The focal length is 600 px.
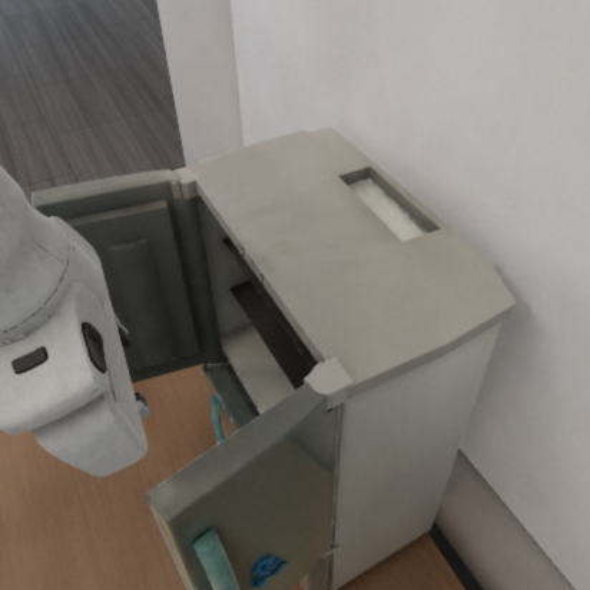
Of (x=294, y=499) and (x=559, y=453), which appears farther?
(x=559, y=453)

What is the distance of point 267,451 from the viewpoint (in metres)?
0.492

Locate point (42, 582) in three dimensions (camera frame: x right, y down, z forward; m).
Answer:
(-0.395, 0.449, 0.975)

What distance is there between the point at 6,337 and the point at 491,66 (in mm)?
475

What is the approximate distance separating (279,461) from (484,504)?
0.523 m

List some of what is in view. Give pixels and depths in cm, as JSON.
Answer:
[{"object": "grey toy fridge", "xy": [341, 285], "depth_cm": 61.3}]

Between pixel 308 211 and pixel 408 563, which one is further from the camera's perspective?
pixel 408 563

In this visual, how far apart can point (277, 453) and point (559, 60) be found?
40.5cm

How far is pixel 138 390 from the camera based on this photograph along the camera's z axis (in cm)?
121.9

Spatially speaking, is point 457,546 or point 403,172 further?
point 457,546

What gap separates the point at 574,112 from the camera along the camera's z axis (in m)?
0.493

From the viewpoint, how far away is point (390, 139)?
761mm

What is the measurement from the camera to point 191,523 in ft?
1.566

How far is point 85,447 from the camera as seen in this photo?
0.385m

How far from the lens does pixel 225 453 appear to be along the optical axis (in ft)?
1.602

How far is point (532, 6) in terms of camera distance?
0.492m

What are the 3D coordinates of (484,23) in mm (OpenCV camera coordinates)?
(178, -254, 546)

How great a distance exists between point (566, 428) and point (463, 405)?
11.4 cm
